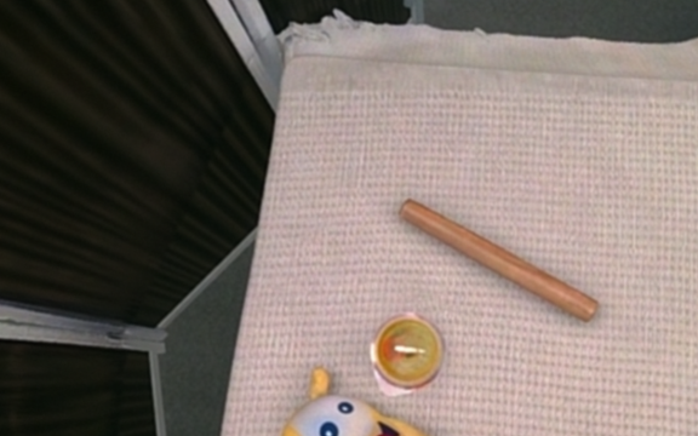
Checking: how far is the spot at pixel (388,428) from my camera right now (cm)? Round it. Roughly 63 cm
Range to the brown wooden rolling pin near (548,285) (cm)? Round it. Roughly 69 cm
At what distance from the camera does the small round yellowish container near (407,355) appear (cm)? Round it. Roughly 67 cm
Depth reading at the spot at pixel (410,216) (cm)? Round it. Roughly 74 cm
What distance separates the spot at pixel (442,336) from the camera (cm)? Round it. Roughly 72 cm
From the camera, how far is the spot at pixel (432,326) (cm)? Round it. Roughly 72 cm
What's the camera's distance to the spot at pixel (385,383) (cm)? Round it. Roughly 72 cm
